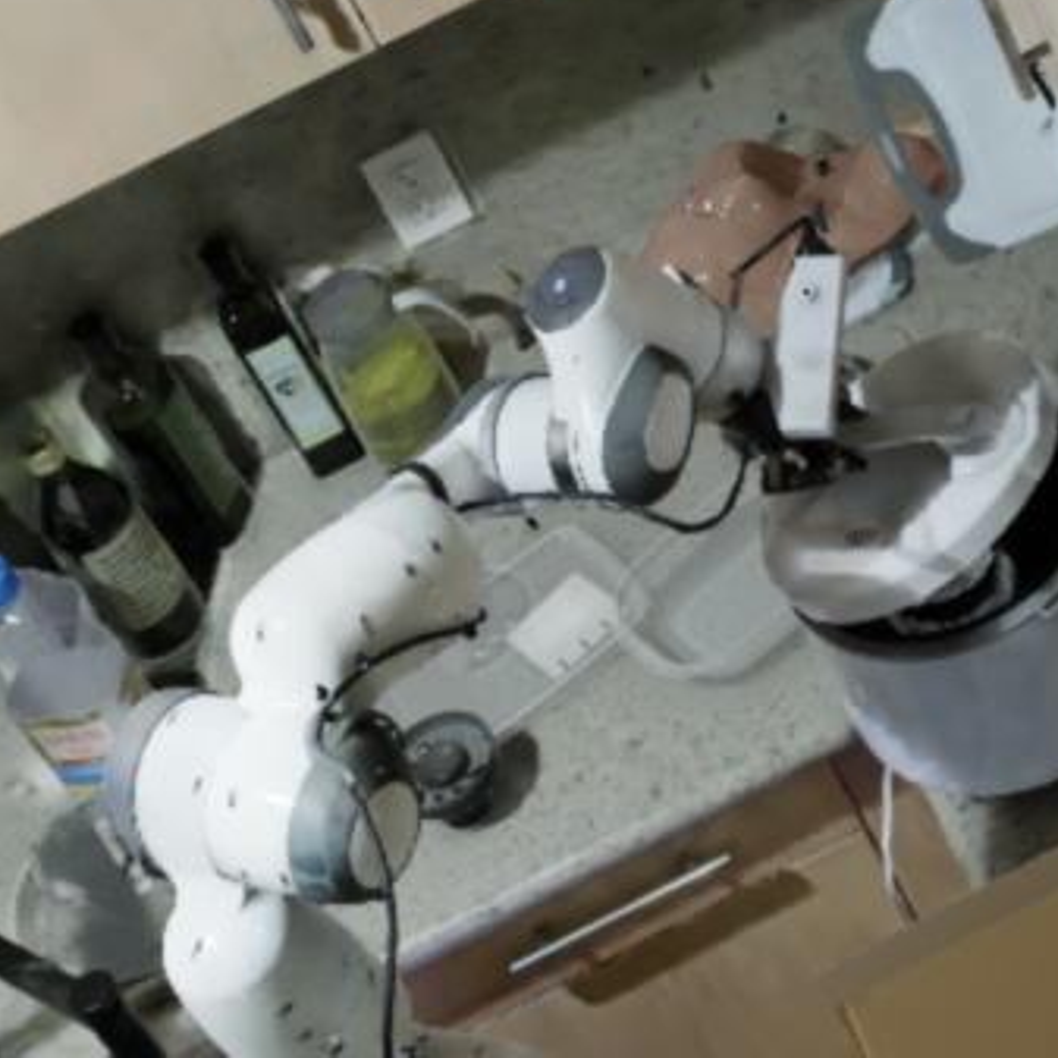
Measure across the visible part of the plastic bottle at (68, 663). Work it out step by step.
Actual size ≈ 10.8 cm
Edges: (6, 712), (109, 632)
Size in pixels = sqrt((109 - 6)^2 + (712 - 632)^2) = 130 px
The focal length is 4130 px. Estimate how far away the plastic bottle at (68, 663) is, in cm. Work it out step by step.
Depth = focal length * actual size / size in pixels = 4130 * 10.8 / 130 = 343.1 cm
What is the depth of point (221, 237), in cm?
360.2
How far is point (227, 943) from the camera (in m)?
2.59
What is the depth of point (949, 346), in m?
3.17
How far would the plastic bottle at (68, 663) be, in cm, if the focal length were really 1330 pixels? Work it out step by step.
Depth = focal length * actual size / size in pixels = 1330 * 10.8 / 130 = 110.5 cm
